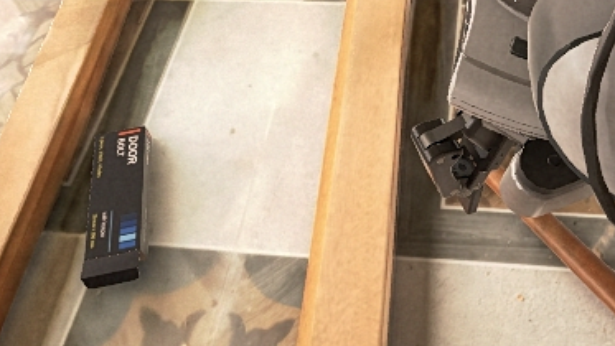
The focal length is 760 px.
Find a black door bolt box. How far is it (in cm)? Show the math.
Location: (112, 198)
Opposite edges: (89, 203), (149, 210)
Apparent span = √((149 − 89)² + (210 − 203)²) = 60 px
True span ≈ 5.3 cm
Depth = focal length × true span ÷ apparent span = 760 × 5.3 ÷ 60 = 67.1 cm
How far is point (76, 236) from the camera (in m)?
0.679
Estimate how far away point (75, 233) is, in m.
0.682
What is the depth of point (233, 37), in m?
0.822
